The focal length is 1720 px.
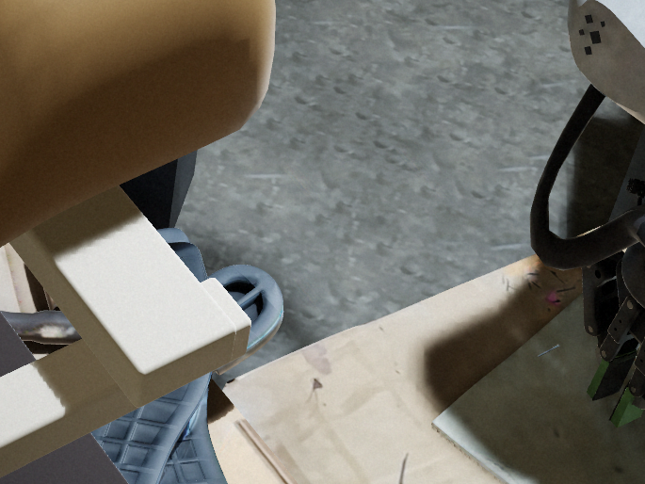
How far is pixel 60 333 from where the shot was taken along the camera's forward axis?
111.7 cm

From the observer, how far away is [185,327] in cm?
50.4

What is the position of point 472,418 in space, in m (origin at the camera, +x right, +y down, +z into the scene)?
(0.105, 0.124, 1.208)

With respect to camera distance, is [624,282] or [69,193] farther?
[624,282]

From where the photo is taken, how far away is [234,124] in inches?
21.77

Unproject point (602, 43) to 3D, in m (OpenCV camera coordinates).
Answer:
(0.164, -0.116, 1.008)

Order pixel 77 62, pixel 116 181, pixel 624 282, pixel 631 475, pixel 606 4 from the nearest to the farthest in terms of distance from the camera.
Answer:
1. pixel 77 62
2. pixel 116 181
3. pixel 606 4
4. pixel 624 282
5. pixel 631 475

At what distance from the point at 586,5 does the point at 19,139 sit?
1.931ft

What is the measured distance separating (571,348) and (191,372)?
2.621 ft

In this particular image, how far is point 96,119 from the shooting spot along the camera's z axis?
1.647 feet

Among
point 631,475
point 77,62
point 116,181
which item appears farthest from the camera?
point 631,475

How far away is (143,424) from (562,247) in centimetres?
28.6

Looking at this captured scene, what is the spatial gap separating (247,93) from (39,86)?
0.08 m

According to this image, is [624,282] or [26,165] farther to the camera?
[624,282]

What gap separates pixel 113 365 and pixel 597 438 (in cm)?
76.1

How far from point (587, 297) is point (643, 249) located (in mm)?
106

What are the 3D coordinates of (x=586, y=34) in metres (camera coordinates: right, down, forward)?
(0.156, -0.123, 1.018)

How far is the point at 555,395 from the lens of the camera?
1.24 metres

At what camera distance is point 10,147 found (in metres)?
0.48

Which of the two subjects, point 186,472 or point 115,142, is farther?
point 186,472

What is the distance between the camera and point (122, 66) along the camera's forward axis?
19.64 inches

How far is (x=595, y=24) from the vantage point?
100.8 cm

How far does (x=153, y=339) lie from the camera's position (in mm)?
500
